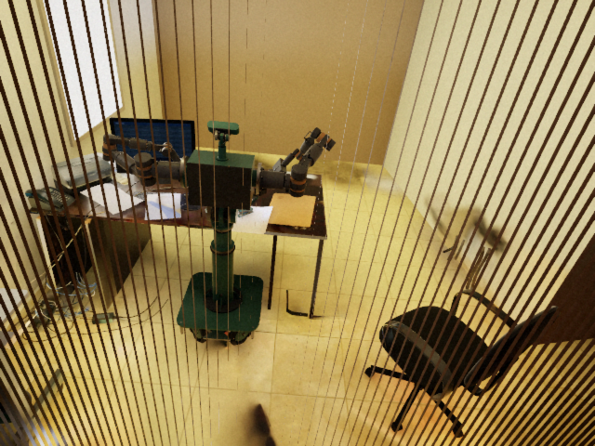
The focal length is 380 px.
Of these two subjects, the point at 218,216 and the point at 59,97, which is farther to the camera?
the point at 59,97

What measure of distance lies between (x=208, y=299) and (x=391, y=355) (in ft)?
3.845

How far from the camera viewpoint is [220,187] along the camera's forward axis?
190.4 centimetres

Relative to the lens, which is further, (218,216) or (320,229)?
(320,229)

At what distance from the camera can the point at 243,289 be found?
2.539 m

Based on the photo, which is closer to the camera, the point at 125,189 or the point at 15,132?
the point at 15,132

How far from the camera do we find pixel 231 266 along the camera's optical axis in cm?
225.0

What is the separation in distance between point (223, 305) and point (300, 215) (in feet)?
2.497

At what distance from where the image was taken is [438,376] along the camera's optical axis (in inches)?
74.03

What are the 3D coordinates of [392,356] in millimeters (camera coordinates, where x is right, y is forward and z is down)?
(503, 1979, 704)

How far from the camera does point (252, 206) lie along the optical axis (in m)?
2.509

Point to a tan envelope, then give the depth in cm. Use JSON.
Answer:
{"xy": [297, 213], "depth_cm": 248.3}

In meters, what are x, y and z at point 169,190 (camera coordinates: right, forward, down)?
(-0.880, 2.584, -0.227)

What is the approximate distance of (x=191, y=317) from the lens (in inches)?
90.19

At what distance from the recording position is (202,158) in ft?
6.202

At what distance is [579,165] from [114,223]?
2555mm

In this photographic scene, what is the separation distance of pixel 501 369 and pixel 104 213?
7.524 feet

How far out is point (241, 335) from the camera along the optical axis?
2397mm
